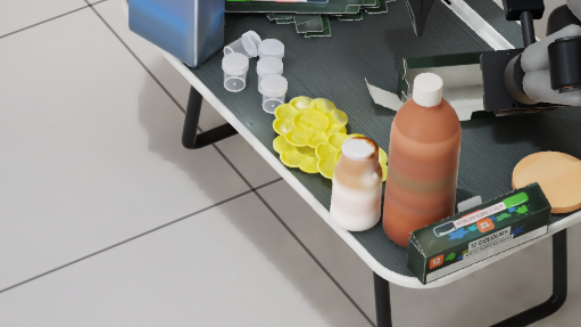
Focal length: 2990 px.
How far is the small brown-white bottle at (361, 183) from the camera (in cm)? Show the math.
Actual size ≈ 5.2 cm
Endpoints: (333, 182), (381, 185)
Size in pixels = √((381 - 333)² + (185 - 182)²) = 48 px
Depth = focal length · actual size / size in pixels = 2990 · 5.2 / 48 = 323.9 cm
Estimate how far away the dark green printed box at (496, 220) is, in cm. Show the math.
Actual size ≈ 16.8 cm
Endpoints: (407, 258), (547, 199)
Size in pixels = √((547 - 407)² + (258 - 199)²) = 152 px
Depth = focal length · actual size / size in pixels = 2990 · 16.8 / 152 = 330.5 cm
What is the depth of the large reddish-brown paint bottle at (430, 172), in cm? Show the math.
Actual size ≈ 7.3 cm
Endpoints: (387, 169), (457, 175)
Size in pixels = √((457 - 387)² + (175 - 169)²) = 70 px
Depth = focal length · actual size / size in pixels = 2990 · 7.3 / 70 = 311.8 cm
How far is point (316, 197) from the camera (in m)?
3.250
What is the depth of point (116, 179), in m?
3.616
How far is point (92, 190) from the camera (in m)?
3.599
